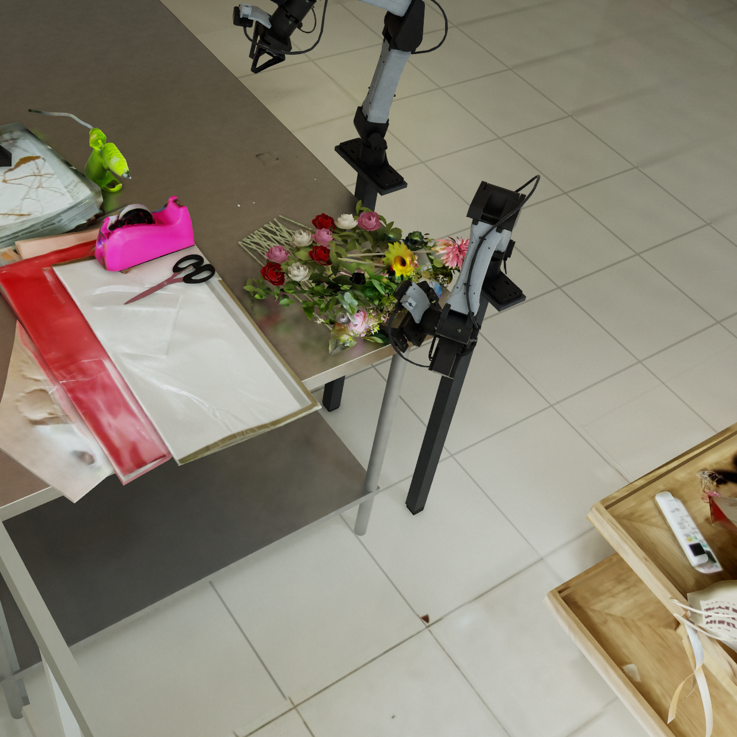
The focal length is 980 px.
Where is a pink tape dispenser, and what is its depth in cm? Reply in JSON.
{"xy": [146, 228], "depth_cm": 208.8}
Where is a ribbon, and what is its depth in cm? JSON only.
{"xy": [691, 639], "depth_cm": 199.3}
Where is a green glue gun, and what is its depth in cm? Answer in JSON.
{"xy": [105, 160], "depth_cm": 223.7}
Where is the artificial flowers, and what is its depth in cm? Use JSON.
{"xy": [405, 265], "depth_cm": 202.1}
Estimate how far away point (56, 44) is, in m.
2.689
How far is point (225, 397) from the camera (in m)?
1.908
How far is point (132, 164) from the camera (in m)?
2.379
